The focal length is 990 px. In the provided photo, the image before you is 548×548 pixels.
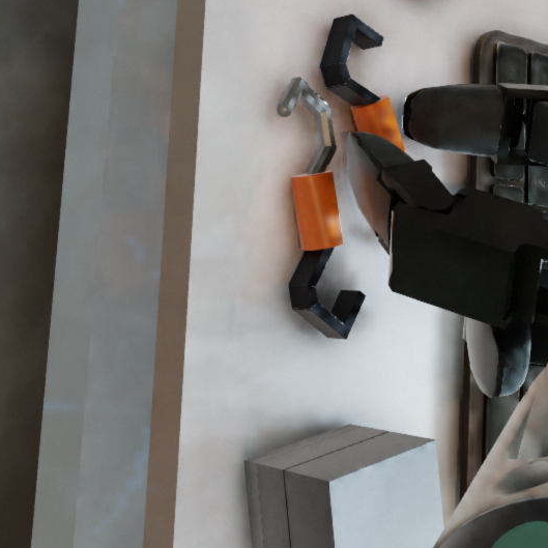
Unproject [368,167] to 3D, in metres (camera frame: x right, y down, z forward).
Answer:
(0.028, -0.032, 0.291)

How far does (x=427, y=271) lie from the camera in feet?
0.881

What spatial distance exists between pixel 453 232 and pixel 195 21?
0.102m

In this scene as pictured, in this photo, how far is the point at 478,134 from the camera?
1.066 feet

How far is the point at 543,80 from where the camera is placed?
0.378 metres

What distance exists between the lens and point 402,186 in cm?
27.5

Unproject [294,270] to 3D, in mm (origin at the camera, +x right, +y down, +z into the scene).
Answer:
(7, -1, 313)

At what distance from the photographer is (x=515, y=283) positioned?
0.262m

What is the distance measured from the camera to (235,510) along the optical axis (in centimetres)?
30.1

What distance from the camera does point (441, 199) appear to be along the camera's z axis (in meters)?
0.270

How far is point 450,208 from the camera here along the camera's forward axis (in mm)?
268
